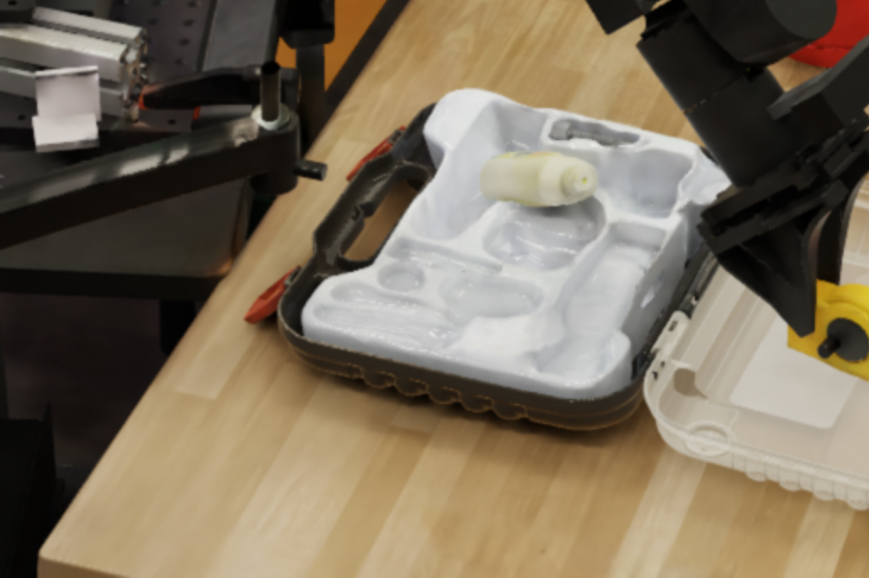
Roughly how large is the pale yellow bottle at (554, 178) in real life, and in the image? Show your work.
Real span ≈ 7.8 cm
Opposite edges: (480, 178), (598, 178)
Apparent span = 598 − 480 = 118 px
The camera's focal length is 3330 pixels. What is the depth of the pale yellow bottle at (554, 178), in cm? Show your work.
Distance from the camera = focal length × real span / apparent span = 3330 × 7.8 / 118 = 220.1 cm
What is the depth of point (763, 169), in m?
1.946
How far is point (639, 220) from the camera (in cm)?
209.0
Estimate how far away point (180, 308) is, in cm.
232.7
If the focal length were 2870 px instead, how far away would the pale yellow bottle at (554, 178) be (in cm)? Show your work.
Distance from the camera = focal length × real span / apparent span = 2870 × 7.8 / 118 = 189.7 cm
